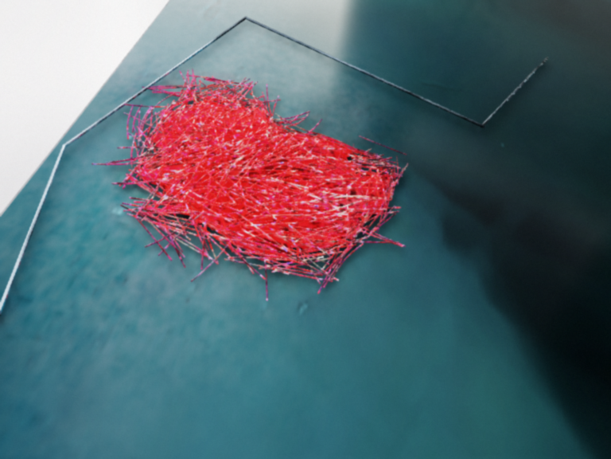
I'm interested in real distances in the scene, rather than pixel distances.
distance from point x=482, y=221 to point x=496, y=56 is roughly 10.3 cm
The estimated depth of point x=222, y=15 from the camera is 22.4 cm.
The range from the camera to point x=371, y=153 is 18.1 cm.
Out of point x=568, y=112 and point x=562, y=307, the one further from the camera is point x=568, y=112.
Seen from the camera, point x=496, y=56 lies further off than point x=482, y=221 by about 7.2 cm.
